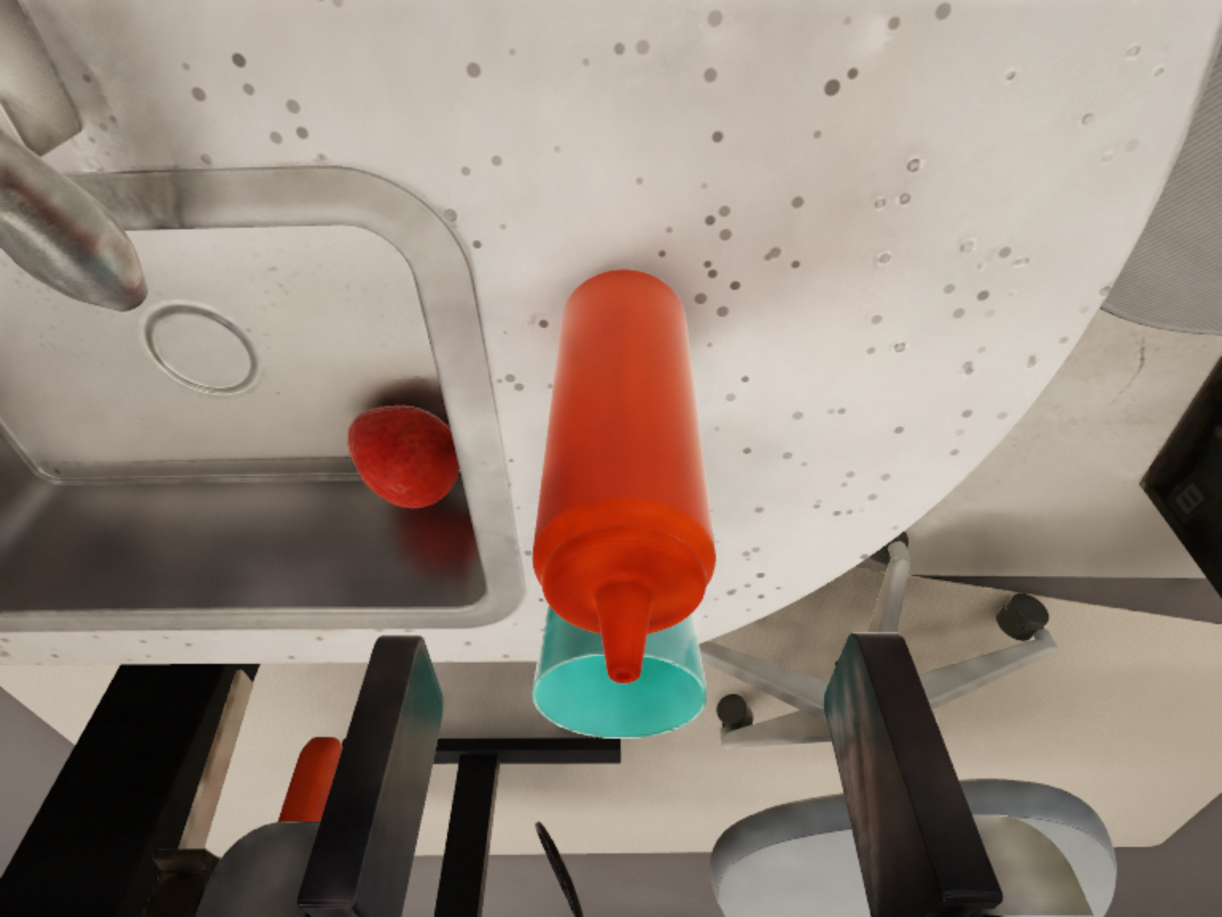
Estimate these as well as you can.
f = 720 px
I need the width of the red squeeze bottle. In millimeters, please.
Maybe 32 mm.
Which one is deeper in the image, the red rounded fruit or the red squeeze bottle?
My answer is the red rounded fruit.
